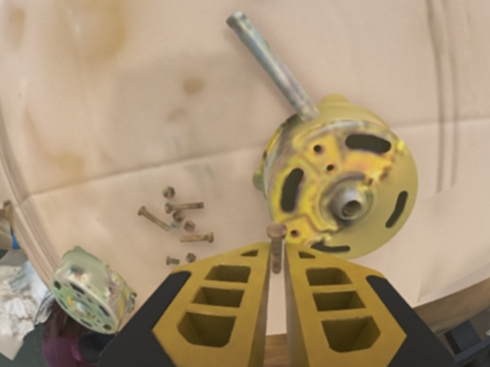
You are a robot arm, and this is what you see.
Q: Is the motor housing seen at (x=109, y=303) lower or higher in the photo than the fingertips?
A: Lower.
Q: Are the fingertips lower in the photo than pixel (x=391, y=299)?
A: No.
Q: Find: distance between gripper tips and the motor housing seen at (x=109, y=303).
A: About 16.2 centimeters.
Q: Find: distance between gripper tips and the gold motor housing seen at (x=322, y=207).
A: About 3.2 centimeters.
